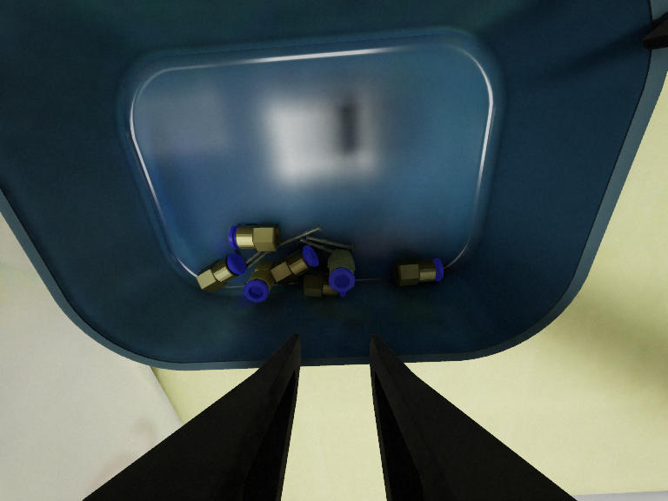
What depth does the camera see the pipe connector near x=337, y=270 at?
5.6 inches.
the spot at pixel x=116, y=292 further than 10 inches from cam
No.
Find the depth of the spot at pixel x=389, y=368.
3.0 inches.
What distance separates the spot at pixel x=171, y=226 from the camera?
6.6 inches.
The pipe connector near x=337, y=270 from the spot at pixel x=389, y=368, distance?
2.8 inches.
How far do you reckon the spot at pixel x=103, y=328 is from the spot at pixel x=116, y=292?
0.8 inches.
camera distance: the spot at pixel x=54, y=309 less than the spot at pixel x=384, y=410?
No.
